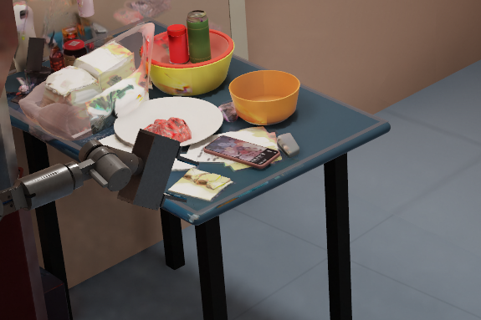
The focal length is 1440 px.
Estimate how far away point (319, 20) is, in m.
4.630
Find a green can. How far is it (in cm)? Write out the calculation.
Location: (195, 37)
Endpoints: (187, 37), (209, 35)
Apparent span = √((209 - 187)² + (37 - 35)²) = 22 px
Physical span ≈ 5.5 cm
Depth = focal length · physical span / apparent span = 1440 · 5.5 / 22 = 360.0 cm
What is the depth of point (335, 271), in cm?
359.8
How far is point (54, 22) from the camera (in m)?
3.794
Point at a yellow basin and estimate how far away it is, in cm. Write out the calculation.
Location: (197, 81)
Endpoints: (153, 84), (229, 65)
Apparent span = √((229 - 153)² + (84 - 65)²) = 78 px
Physical span ≈ 19.1 cm
Depth = focal length · physical span / apparent span = 1440 · 19.1 / 78 = 352.6 cm
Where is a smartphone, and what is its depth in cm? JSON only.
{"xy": [225, 149], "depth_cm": 326.6}
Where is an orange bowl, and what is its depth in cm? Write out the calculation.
Location: (250, 100)
Endpoints: (231, 97), (297, 97)
Apparent span = 297 - 231 = 66 px
Physical span ≈ 15.3 cm
Depth = focal length · physical span / apparent span = 1440 · 15.3 / 66 = 333.8 cm
